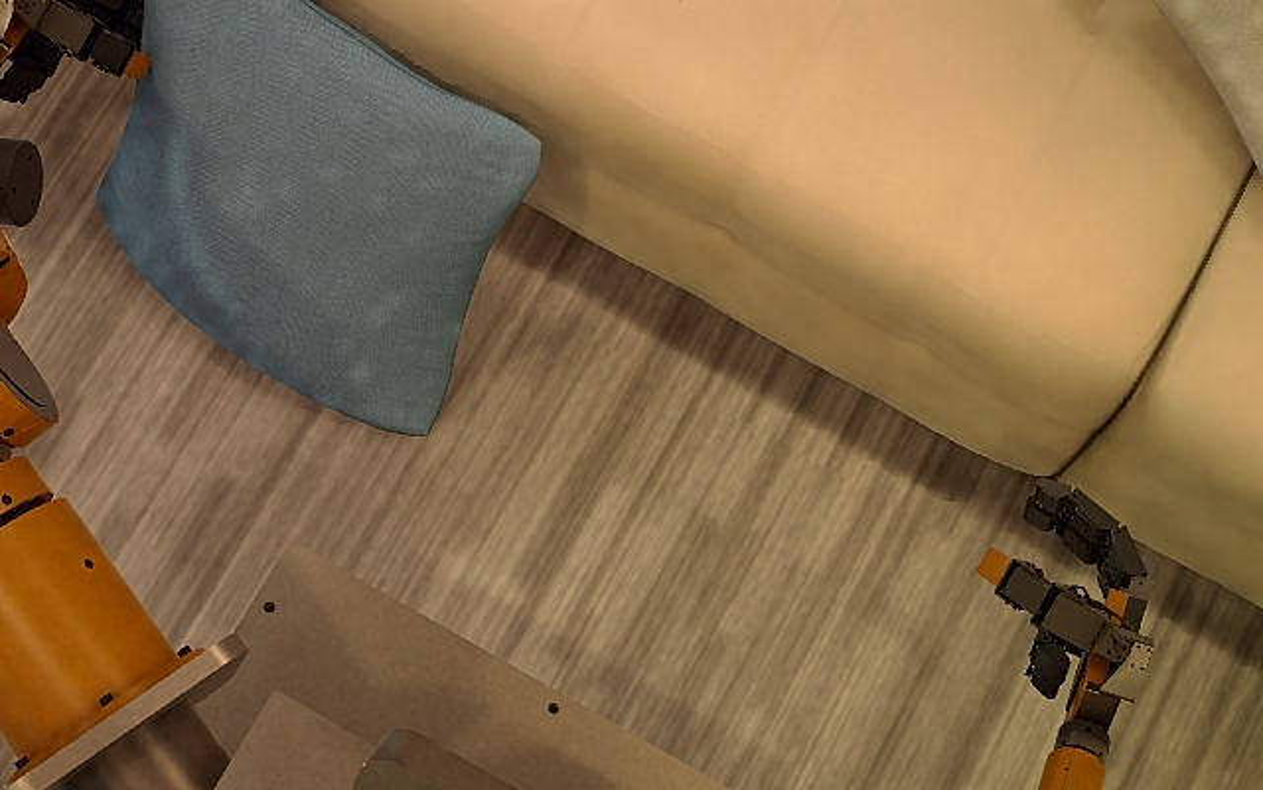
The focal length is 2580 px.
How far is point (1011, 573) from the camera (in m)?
2.200
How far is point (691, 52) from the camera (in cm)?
238.1
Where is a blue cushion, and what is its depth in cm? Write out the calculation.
Position in the image: (354, 269)
Endpoints: (126, 124), (481, 272)
Apparent span = √((481 − 126)² + (272 − 124)²) = 385 px
True span ≈ 37.7 cm
Distance from the camera = focal length × true span / apparent span = 2580 × 37.7 / 385 = 252.6 cm
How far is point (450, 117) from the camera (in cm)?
240.0
